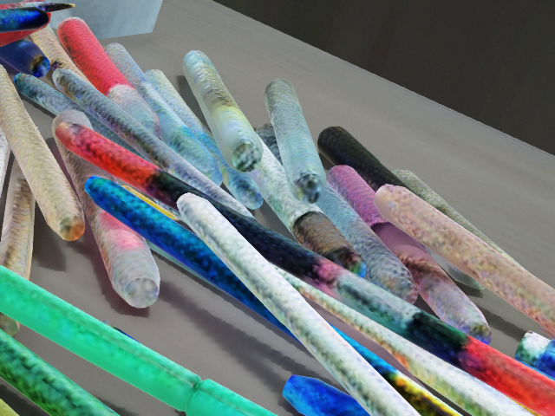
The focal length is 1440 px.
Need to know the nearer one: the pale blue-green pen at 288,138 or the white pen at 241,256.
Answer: In this photo, of the pale blue-green pen at 288,138 and the white pen at 241,256, the one closer to the camera is the white pen.
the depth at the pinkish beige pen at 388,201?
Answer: The pinkish beige pen at 388,201 is at a depth of 42 centimetres.
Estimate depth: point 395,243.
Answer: Point 395,243 is at a depth of 42 centimetres.
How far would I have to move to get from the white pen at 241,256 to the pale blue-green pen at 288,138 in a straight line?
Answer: From the white pen at 241,256 to the pale blue-green pen at 288,138 it is 12 centimetres.
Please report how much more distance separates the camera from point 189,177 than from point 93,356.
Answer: Subtracting the depth of point 93,356 from that of point 189,177 gives 12 centimetres.
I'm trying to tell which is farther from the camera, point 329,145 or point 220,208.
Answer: Of point 329,145 and point 220,208, the more distant from the viewpoint is point 329,145.
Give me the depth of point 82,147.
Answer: The distance from the camera to point 82,147 is 39 centimetres.
